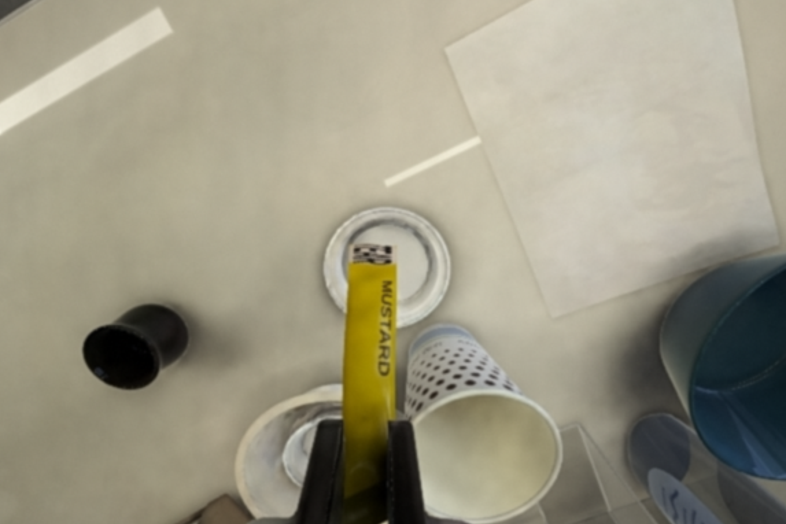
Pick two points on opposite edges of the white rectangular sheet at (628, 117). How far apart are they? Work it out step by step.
Physical size ≈ 18.1 cm
Edges: (489, 163), (747, 79)
Size in the image = √((747 - 489)² + (163 - 79)²) = 271 px
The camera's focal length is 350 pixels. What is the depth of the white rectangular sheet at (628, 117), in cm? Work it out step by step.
Distance from the camera = focal length × physical size / size in the image = 350 × 18.1 / 271 = 23.4 cm
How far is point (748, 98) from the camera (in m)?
0.241
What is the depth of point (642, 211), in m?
0.262
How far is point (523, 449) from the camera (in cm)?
21.4
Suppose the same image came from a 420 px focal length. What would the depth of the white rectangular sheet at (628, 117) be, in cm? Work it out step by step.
Distance from the camera = focal length × physical size / size in the image = 420 × 18.1 / 271 = 28.1 cm
